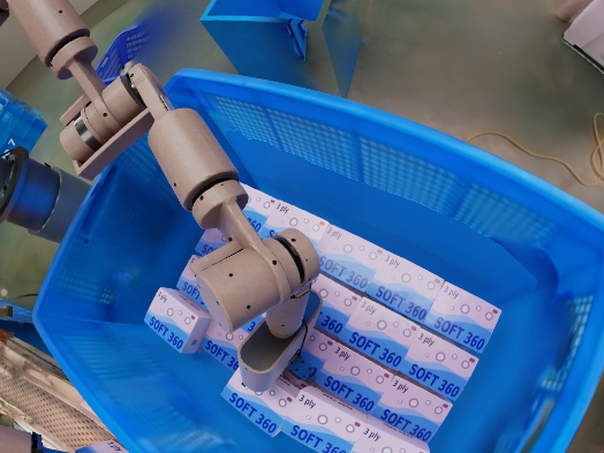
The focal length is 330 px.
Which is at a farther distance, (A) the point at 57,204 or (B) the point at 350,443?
(A) the point at 57,204

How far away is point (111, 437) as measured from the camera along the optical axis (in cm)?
41.6

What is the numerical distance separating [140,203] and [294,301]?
1.364 feet

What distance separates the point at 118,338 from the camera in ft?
1.844

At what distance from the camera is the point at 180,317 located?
1.984 ft

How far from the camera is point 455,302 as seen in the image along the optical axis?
52.6 centimetres

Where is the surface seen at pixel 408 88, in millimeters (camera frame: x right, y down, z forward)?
(491, -641, 1362)

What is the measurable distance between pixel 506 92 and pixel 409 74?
0.473 meters

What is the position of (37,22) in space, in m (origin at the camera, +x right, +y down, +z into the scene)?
(-0.312, -0.257, 0.247)

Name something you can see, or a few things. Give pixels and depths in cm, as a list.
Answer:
- tissue pack (393, 285): 56.6 cm
- blue crate (292, 30): 102.6 cm

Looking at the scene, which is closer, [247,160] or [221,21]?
[247,160]

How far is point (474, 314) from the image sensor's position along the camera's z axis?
0.511 metres

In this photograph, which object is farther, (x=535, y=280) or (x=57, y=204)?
(x=57, y=204)

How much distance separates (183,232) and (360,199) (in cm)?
39.1

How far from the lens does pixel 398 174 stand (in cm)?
46.3

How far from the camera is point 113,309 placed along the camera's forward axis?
0.596 metres

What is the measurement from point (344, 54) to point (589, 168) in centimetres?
118.8

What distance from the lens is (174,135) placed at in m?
0.296
